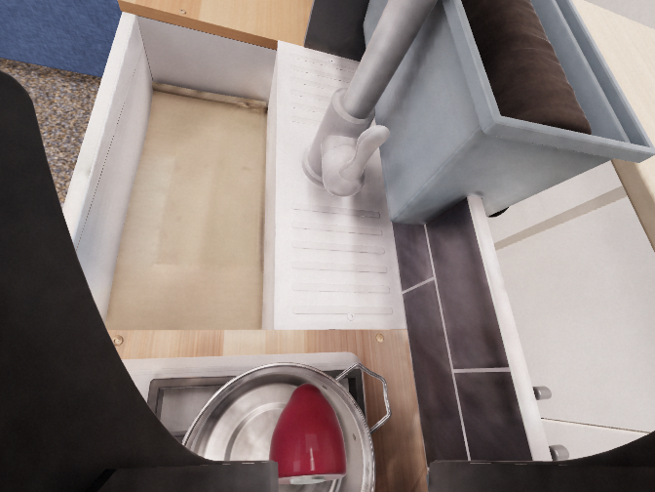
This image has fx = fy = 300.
### Which has the larger depth value, the tap lever at [350, 176] or the faucet at [397, 38]?
A) the tap lever B) the faucet
A

### Which has the larger depth value, the spot at pixel [201, 336] or the spot at pixel [123, 135]?
A) the spot at pixel [123, 135] B) the spot at pixel [201, 336]
A

### Which has the larger depth value, the spot at pixel [104, 281] or the spot at pixel [457, 225]?
A) the spot at pixel [457, 225] B) the spot at pixel [104, 281]
B

